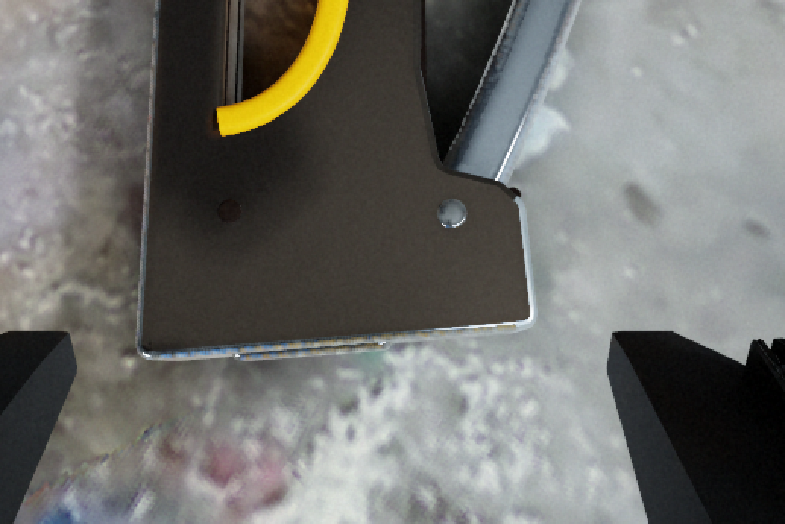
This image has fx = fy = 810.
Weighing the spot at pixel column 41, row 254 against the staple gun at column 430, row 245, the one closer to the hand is the staple gun at column 430, row 245.
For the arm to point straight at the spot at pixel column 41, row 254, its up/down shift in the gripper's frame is 1.8 cm down.
